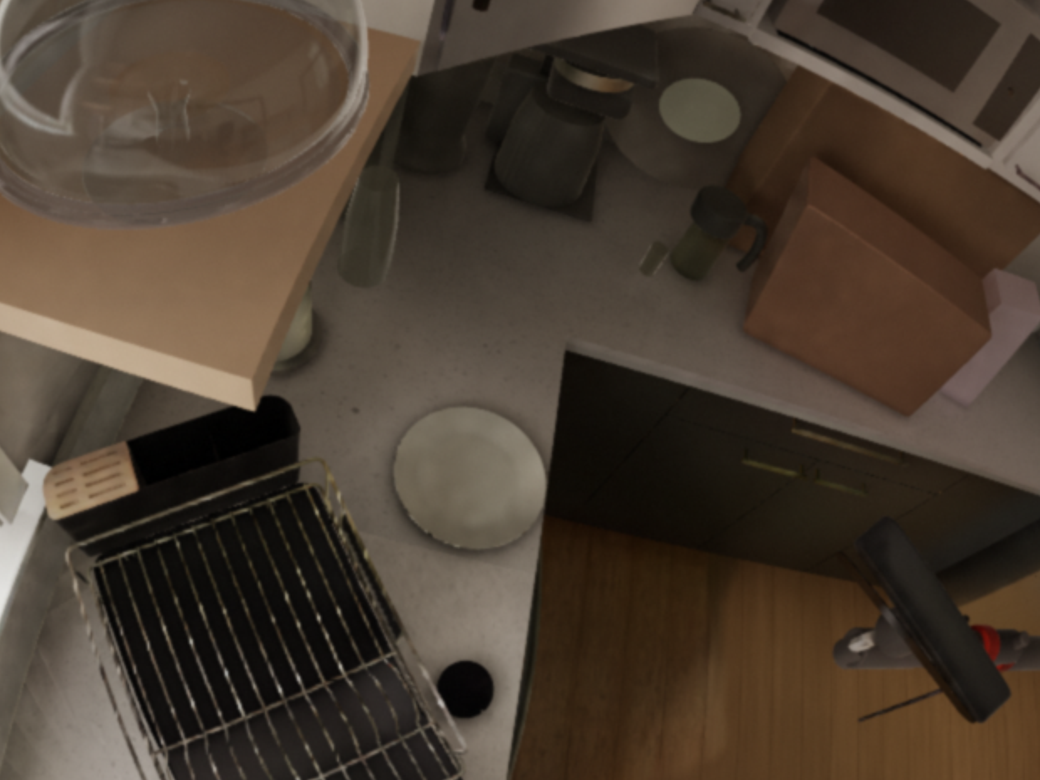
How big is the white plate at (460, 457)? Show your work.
Real size ≈ 21.9 cm
Edge pixels: (394, 478), (544, 478)
Size in the image = 544 - 394 = 150 px
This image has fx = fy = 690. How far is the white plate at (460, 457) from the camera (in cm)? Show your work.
Depth = focal length × real size / size in the image = 690 × 21.9 / 150 = 100.7 cm
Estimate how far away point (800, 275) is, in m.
1.152
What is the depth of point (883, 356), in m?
1.229
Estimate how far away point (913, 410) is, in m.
1.314
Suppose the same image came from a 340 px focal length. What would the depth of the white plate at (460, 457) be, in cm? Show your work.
Depth = focal length × real size / size in the image = 340 × 21.9 / 150 = 49.6 cm
